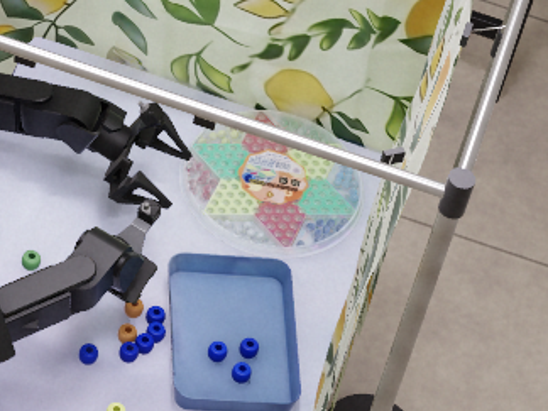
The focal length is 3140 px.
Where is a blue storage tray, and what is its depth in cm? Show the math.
Location: (252, 296)
Edges: (171, 337), (295, 330)
Span in the image = √((295 − 171)² + (337 − 330)²) = 124 px
Physical span ≈ 18.0 cm
Depth = focal length × physical span ÷ span in the image = 3140 × 18.0 ÷ 124 = 455.8 cm
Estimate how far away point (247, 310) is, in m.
4.580
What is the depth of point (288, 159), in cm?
474.7
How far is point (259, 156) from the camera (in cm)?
474.3
